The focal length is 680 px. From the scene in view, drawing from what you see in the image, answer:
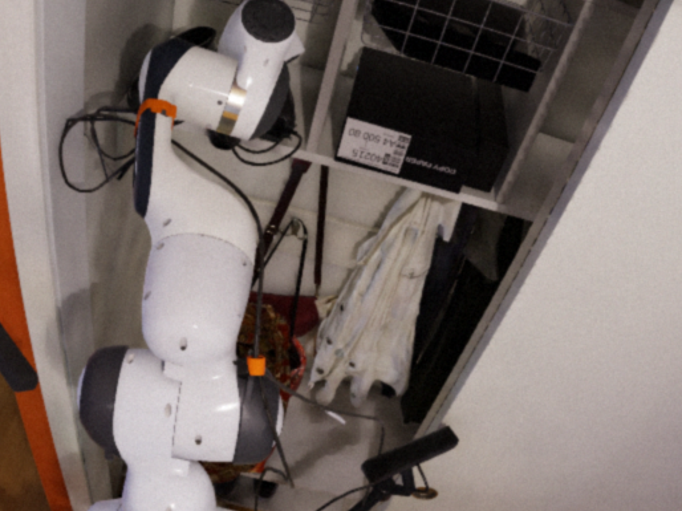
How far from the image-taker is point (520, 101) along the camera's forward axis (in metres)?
1.158

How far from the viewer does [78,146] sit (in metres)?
0.943

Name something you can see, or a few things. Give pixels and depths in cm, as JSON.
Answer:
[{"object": "sling bag", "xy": [304, 327], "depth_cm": 185.1}, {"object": "white jacket", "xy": [354, 345], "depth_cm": 167.4}, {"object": "copy paper box", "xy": [397, 138], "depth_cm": 111.3}]

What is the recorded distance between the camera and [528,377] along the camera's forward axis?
3.367ft

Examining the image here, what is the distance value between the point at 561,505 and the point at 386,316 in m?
0.615

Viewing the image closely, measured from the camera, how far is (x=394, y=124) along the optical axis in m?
1.114

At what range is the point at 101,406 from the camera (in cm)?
63.4

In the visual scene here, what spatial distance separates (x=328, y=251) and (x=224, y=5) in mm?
658

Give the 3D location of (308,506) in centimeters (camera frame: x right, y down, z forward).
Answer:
(-10.1, 75.3, 196.3)

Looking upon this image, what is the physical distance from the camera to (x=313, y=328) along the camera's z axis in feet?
6.125

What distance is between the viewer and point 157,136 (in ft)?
2.400

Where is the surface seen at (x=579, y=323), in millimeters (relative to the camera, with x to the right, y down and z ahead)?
(340, 96, 933)

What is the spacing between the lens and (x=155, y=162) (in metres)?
0.710
